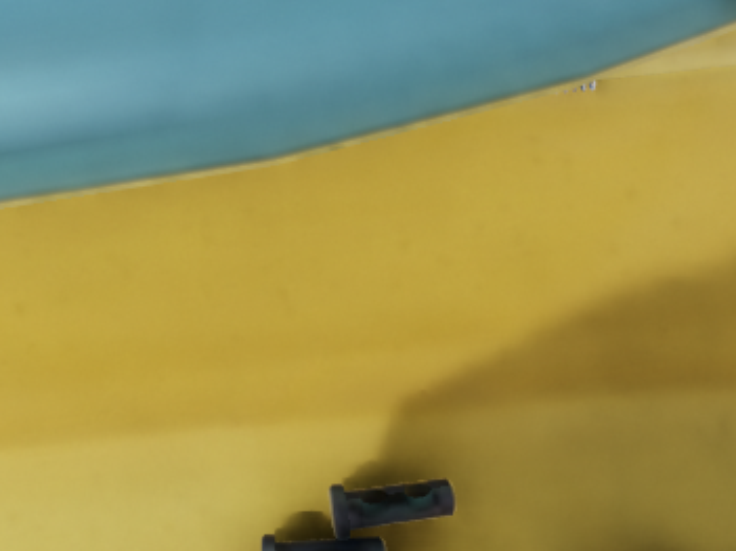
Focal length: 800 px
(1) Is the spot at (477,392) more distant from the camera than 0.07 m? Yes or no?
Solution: yes
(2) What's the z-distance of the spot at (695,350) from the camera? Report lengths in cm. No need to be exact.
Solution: 12 cm, roughly.
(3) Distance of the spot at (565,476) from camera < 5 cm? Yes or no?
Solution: no
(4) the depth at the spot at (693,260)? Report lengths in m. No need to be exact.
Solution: I'd estimate 0.12 m.
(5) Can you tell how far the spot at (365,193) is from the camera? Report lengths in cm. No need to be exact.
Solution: 12 cm, roughly.
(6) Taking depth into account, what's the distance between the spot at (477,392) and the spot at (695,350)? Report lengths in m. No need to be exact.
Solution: It comes to 0.03 m.
